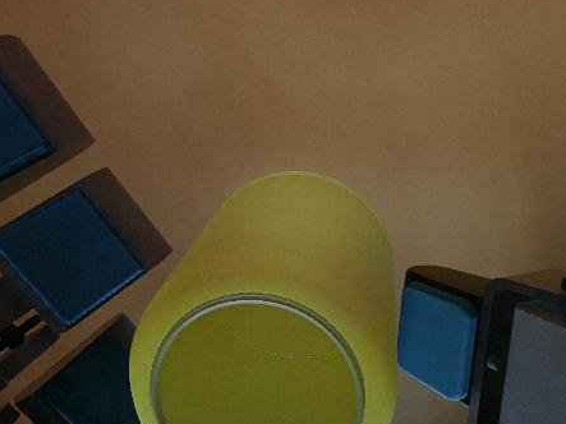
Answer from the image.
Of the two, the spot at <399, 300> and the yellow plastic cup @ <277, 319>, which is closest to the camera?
the yellow plastic cup @ <277, 319>
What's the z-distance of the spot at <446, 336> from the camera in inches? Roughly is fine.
3 inches
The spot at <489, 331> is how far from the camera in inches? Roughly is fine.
3 inches
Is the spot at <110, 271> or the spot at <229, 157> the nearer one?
the spot at <110, 271>
